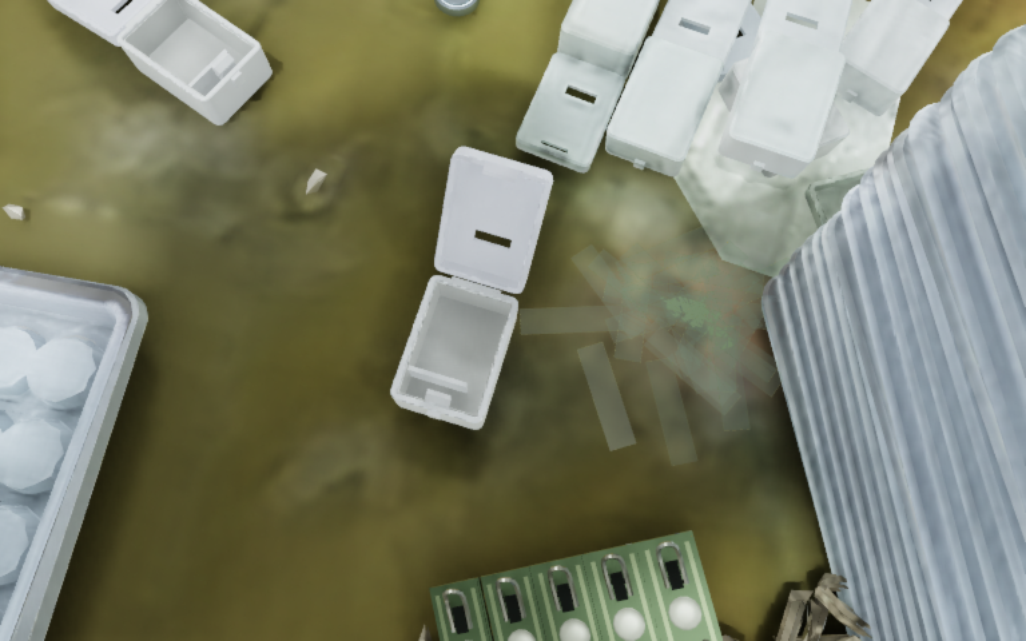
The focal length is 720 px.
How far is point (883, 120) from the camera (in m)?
0.171
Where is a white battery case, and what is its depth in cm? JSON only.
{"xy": [466, 323], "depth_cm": 15.1}
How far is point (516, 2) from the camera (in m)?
0.177
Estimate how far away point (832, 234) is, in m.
0.121
